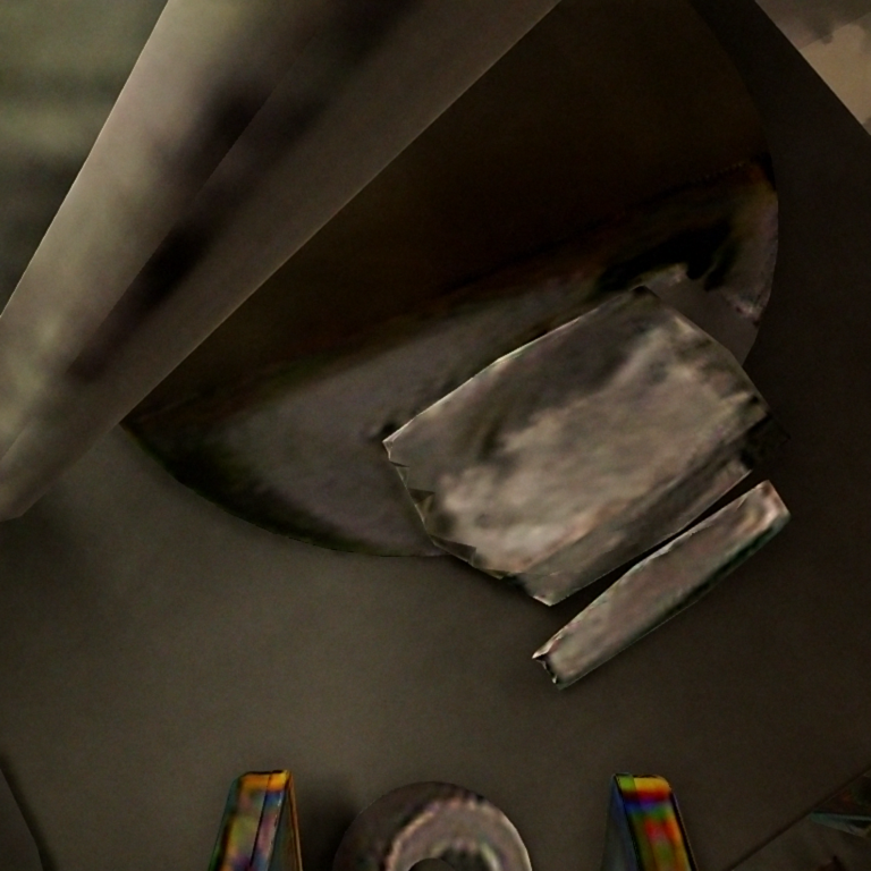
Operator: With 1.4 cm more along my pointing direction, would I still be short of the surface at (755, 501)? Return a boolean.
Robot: True
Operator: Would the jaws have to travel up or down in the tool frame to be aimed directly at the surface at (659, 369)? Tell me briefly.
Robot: Move up.
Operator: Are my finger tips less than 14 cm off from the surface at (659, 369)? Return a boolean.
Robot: True
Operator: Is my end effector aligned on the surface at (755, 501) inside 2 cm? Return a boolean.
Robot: False
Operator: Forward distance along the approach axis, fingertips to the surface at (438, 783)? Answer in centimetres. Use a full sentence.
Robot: The axial distance from the jaws to the surface at (438, 783) is 1.0 cm.
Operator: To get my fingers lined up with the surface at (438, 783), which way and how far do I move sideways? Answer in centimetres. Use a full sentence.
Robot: The arm's lateral step to align the jaws with the surface at (438, 783) is 0.1 cm to the left.
